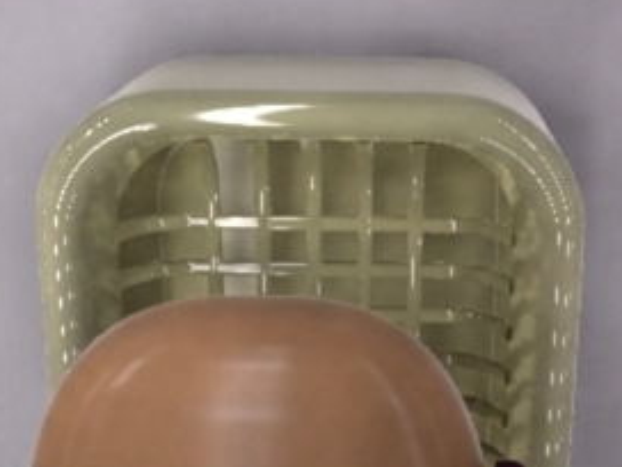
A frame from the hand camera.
When the point at <419, 241> and the point at <222, 452> are compared by distance to the camera, the closer is the point at <222, 452>.
Relative to the camera, the point at <335, 67> sits at a depth of 0.15 metres.
The camera is separated from the point at <179, 46> by 0.17 metres.
From the point at <419, 241> to the point at <335, 67> it is 0.03 metres.
